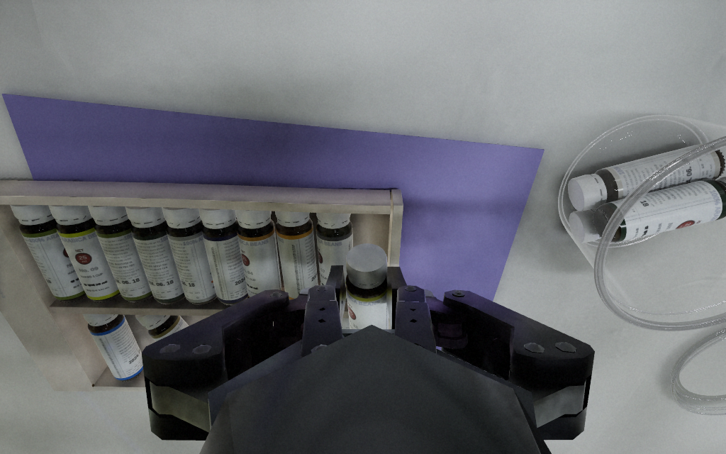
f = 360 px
> The bottle at x=258, y=273 is how far from the camera? Use inches.
9.7
> Find the depth of point x=661, y=416. Use inches.
14.6
> Find the distance between point x=27, y=107 and the camera. Use inches.
8.5
> Would you say point x=622, y=115 or point x=426, y=269 is farther from the camera?
point x=426, y=269
